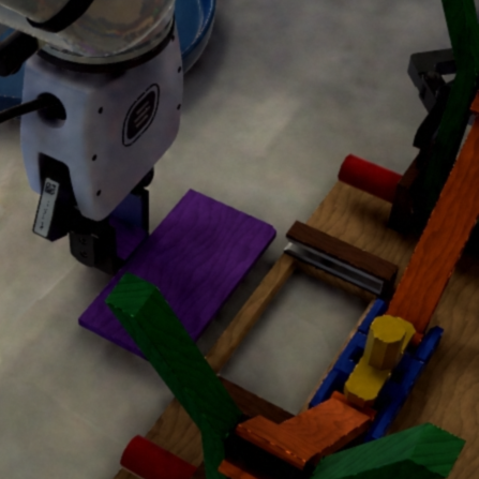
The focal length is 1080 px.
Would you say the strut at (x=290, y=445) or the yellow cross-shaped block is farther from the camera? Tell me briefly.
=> The yellow cross-shaped block is further away.
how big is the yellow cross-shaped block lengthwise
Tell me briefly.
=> My estimate is 5.3 centimetres.
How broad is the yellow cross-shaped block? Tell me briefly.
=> Roughly 1.9 centimetres.
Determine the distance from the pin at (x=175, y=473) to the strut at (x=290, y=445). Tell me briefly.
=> approx 10.9 centimetres
